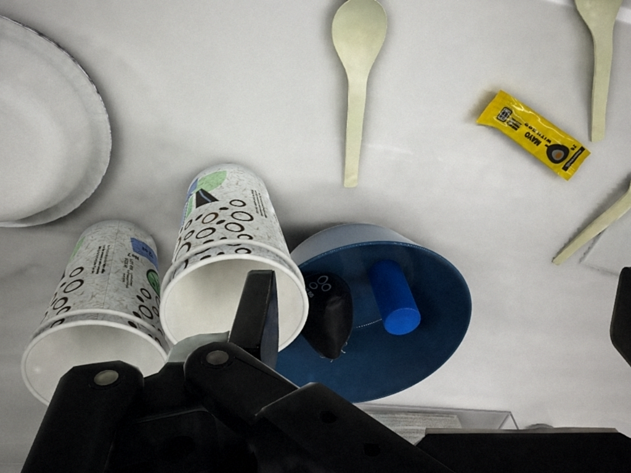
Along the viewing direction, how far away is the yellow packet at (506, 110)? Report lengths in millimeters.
approx. 459 millimeters
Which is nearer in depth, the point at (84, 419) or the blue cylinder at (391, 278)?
the point at (84, 419)
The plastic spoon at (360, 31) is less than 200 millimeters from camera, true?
no
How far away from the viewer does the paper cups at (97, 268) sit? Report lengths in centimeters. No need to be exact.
approx. 42 centimeters
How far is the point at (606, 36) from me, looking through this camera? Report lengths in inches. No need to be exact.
approx. 17 inches
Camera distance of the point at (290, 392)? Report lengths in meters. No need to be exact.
approx. 0.10 meters
